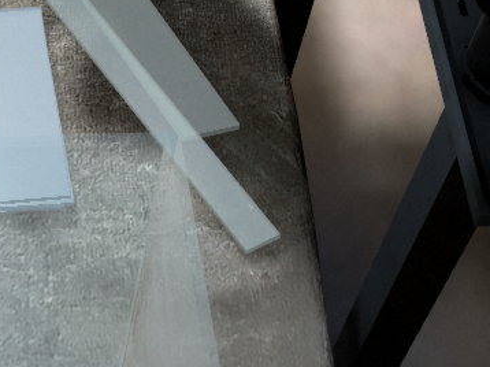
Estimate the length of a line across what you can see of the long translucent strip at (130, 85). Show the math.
Physical span ≈ 2.3 cm
Endpoints: (120, 94), (148, 72)
Apparent span = √((148 - 120)² + (94 - 72)²) = 36 px
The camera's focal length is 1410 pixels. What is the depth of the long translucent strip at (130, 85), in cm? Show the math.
Distance from the camera = focal length · physical span / apparent span = 1410 · 2.3 / 36 = 90.1 cm
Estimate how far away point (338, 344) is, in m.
1.241
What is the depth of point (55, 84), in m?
0.882
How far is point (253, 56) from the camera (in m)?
0.914
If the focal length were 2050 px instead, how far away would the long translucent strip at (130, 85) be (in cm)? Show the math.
Distance from the camera = focal length · physical span / apparent span = 2050 · 2.3 / 36 = 131.0 cm
